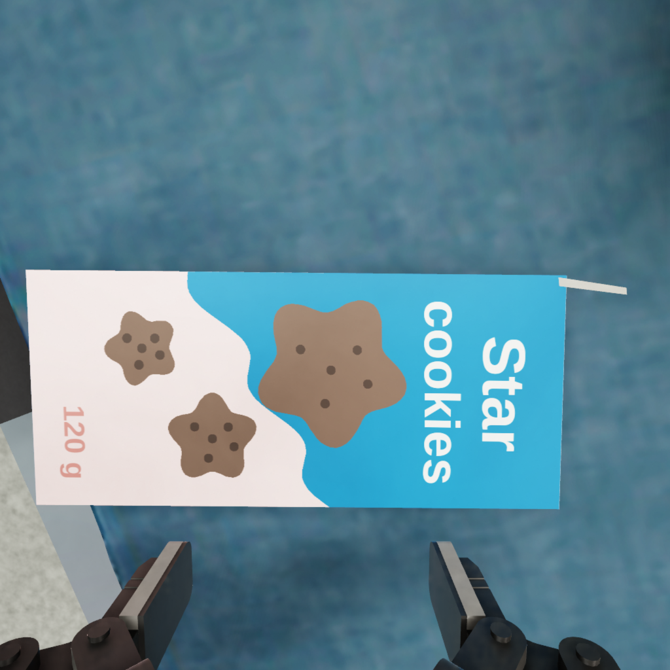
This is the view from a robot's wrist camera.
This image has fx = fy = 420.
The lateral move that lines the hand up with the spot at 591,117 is one hundred twenty-seven millimetres right.
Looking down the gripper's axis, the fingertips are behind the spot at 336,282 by seventeen millimetres.
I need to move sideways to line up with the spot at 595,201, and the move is one hundred thirty-one millimetres right.
